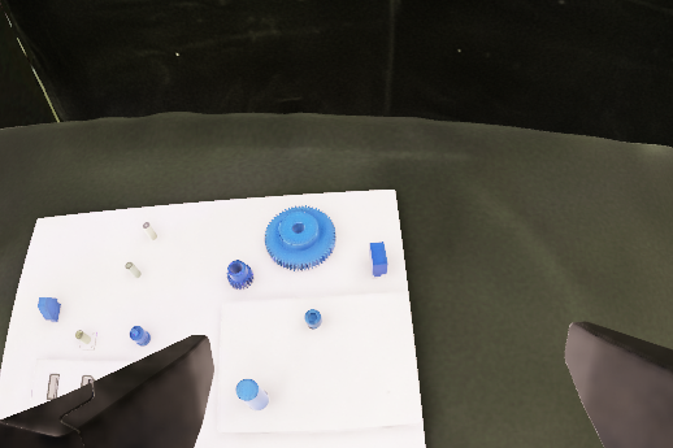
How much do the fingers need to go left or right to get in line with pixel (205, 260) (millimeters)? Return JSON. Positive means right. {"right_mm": -138}
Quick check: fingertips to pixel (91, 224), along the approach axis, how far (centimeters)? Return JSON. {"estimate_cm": 31.9}
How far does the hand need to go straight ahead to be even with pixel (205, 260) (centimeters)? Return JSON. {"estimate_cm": 28.7}
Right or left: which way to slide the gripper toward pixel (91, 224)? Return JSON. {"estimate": "left"}
